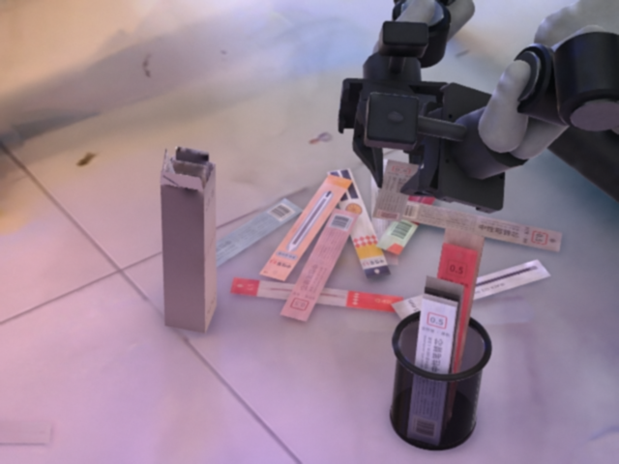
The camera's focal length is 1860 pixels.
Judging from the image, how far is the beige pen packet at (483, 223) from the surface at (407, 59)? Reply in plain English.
Looks like 0.26 m.
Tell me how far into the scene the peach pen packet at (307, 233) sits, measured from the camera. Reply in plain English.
The camera is 1.94 m from the peach pen packet at (307, 233).
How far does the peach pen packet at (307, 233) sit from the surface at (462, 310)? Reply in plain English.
About 0.30 m, straight-line.
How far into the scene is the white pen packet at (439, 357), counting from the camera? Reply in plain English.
Close to 1.65 m.
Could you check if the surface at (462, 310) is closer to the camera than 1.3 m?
no
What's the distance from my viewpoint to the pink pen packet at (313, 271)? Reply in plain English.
Depth: 1.90 m.
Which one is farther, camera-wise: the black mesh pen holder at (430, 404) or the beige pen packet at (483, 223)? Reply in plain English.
Probably the beige pen packet.
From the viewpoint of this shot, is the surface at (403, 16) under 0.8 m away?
no
